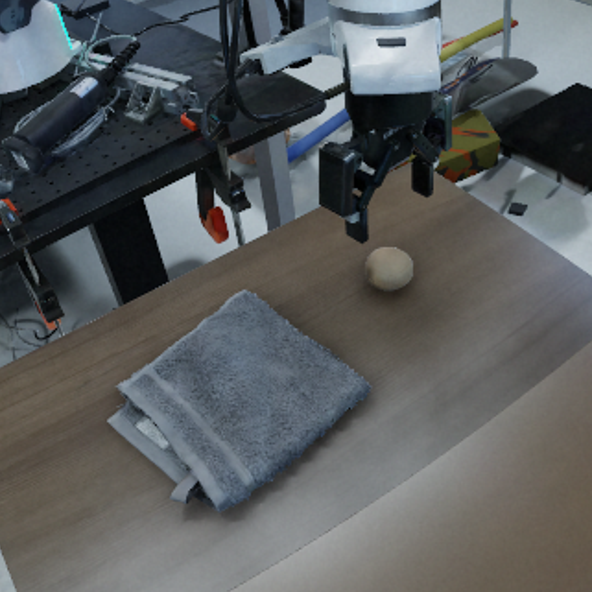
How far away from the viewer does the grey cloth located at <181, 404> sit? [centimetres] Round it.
59
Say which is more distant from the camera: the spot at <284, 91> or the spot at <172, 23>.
spot at <172, 23>
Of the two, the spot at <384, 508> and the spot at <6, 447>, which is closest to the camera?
spot at <384, 508>
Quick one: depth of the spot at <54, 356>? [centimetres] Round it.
67
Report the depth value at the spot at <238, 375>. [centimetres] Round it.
60
